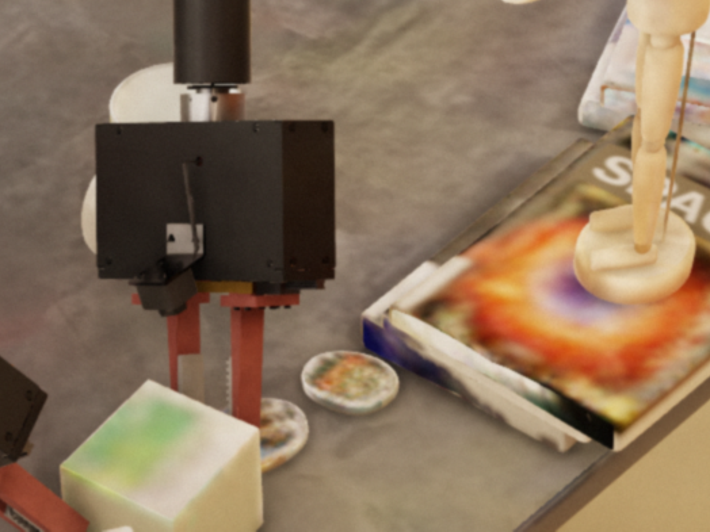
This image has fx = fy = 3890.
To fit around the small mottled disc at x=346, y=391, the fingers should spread 0.2 ft.
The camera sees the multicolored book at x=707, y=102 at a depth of 7.8 ft.
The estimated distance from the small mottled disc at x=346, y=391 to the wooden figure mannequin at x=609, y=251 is 0.6 ft.
